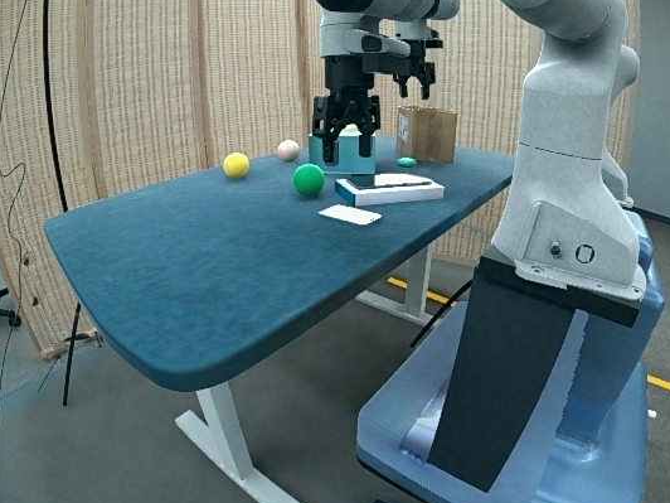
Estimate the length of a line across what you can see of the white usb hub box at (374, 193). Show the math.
True size ≈ 21.3 cm
Endpoints: (336, 192), (443, 195)
Apparent size = √((443 - 336)² + (195 - 192)²) = 107 px
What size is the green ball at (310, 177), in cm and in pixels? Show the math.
True size ≈ 6.0 cm
Endpoints: (297, 191), (319, 169)
Apparent size = √((319 - 297)² + (191 - 169)²) = 31 px
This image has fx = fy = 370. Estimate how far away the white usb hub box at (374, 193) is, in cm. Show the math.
Distance = focal length · true size / apparent size = 370 · 21.3 / 107 = 73.7 cm
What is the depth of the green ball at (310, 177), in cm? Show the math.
Distance = focal length · true size / apparent size = 370 · 6.0 / 31 = 71.6 cm
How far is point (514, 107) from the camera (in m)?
1.532
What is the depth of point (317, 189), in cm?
69.4
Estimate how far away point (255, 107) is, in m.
1.520
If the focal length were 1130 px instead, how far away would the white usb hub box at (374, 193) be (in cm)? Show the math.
Distance = focal length · true size / apparent size = 1130 · 21.3 / 107 = 224.9 cm
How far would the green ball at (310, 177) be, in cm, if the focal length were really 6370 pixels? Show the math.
Distance = focal length · true size / apparent size = 6370 · 6.0 / 31 = 1232.9 cm
